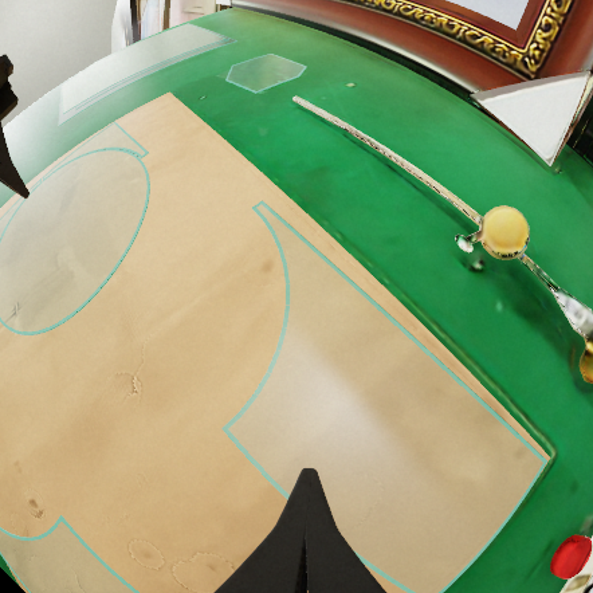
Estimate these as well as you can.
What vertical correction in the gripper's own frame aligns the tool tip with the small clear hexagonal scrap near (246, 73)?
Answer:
242 millimeters up
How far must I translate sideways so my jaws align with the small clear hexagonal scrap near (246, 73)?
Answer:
81 millimeters to the left
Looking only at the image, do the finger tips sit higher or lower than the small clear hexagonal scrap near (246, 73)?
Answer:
lower
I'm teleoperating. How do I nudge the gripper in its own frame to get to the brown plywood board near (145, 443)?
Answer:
83 millimeters to the left, 19 millimeters down, 22 millimeters forward
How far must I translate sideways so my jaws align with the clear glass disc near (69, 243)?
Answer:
180 millimeters to the left
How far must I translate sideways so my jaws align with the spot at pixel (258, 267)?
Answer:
30 millimeters to the left
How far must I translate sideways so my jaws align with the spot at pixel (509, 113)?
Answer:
193 millimeters to the right
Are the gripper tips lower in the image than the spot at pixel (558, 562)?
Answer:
no
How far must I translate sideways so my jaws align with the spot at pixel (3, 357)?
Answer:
222 millimeters to the left
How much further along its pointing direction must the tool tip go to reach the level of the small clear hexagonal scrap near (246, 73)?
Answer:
approx. 272 millimeters
